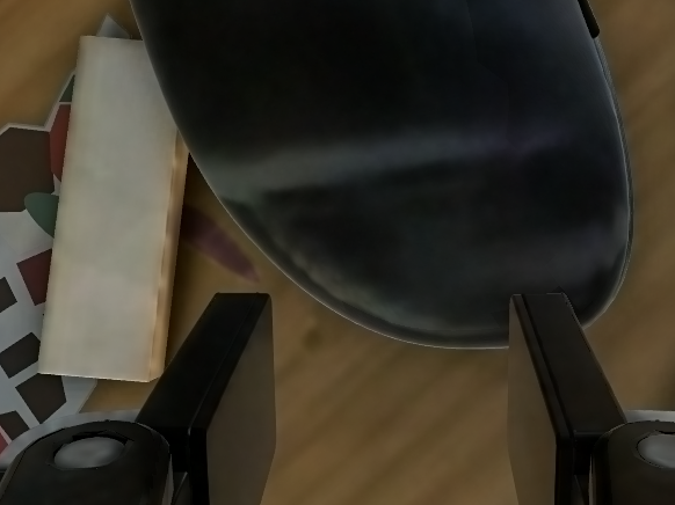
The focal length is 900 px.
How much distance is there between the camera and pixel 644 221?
19.7 centimetres

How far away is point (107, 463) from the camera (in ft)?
0.226

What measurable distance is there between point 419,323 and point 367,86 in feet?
0.140

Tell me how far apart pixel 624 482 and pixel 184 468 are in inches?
1.43

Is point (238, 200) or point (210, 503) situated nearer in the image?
point (210, 503)

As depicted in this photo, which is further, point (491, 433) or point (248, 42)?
point (491, 433)

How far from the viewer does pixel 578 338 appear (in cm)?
9.5

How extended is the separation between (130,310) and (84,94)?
0.049 meters

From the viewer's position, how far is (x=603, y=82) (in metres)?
0.159

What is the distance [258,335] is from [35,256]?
0.430 ft

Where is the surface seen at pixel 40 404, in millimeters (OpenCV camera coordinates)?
(-68, 35, 217)

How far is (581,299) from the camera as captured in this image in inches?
6.09

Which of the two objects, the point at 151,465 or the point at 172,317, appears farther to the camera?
the point at 172,317

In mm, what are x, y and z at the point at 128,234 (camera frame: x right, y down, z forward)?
(-46, -4, 201)

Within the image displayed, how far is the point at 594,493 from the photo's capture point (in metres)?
0.064

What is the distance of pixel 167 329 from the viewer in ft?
0.699

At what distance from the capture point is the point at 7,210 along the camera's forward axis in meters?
0.221
